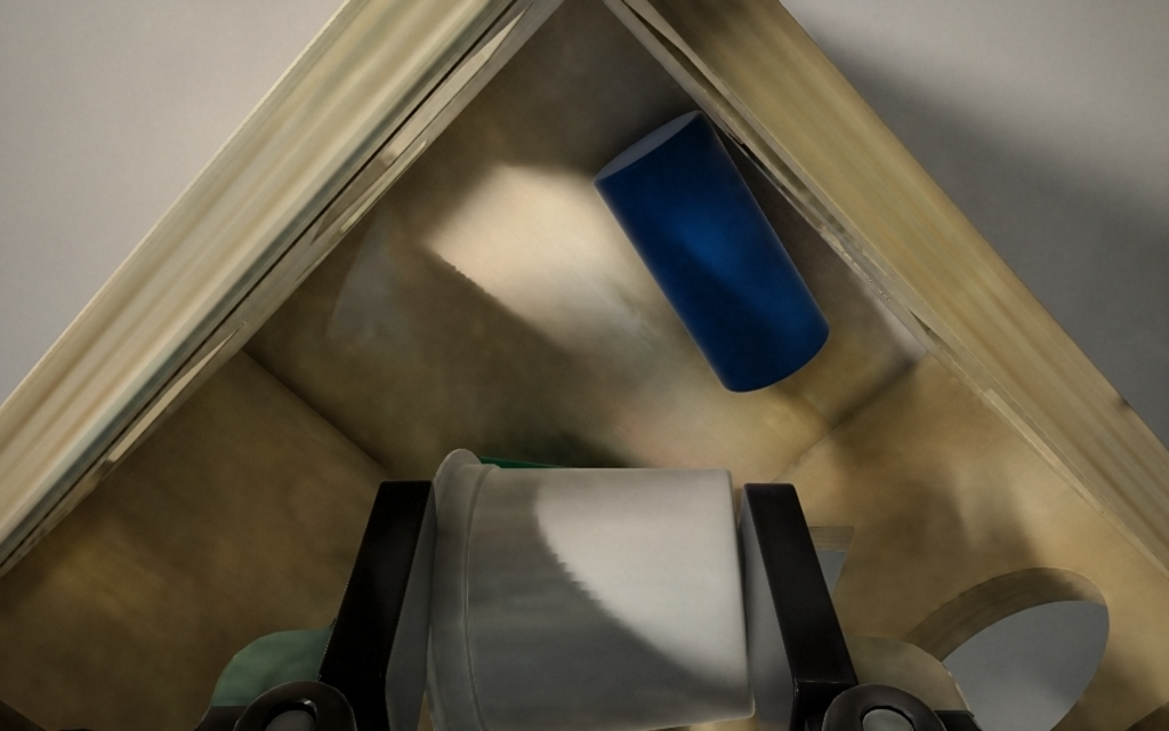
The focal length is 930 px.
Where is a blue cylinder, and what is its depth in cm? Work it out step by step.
Position in the image: (710, 221)
Opposite edges: (641, 138), (793, 373)
Apparent span = √((793 - 641)² + (373 - 138)²) = 280 px
Actual span ≈ 6.1 cm
Distance = focal length × actual span / apparent span = 930 × 6.1 / 280 = 20.3 cm
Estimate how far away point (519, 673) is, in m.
0.13
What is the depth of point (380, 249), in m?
0.23
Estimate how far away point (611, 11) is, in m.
0.21
